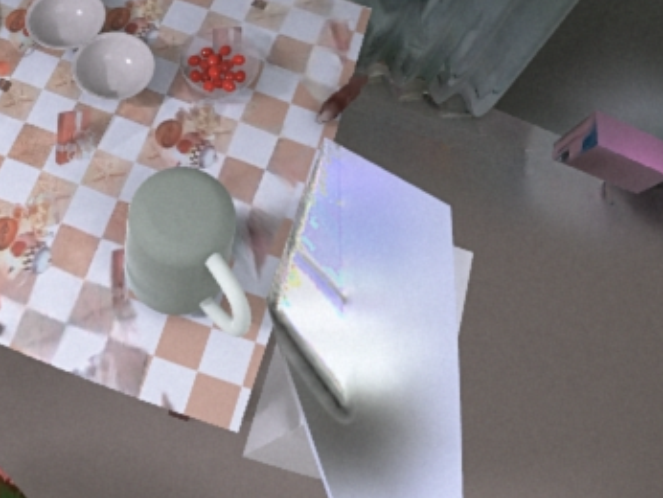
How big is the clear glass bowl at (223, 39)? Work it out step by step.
Real size ≈ 13.2 cm
Opposite edges: (182, 74), (256, 49)
Size in the image = sqrt((256 - 182)^2 + (74 - 49)^2) = 78 px
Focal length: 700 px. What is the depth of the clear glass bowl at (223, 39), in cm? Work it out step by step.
Depth = focal length * real size / size in the image = 700 * 13.2 / 78 = 118.5 cm
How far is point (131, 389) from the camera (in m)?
0.898
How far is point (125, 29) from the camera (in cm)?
115.4
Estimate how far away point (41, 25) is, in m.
1.095
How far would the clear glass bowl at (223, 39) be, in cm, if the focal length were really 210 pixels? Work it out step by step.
Depth = focal length * real size / size in the image = 210 * 13.2 / 78 = 35.5 cm
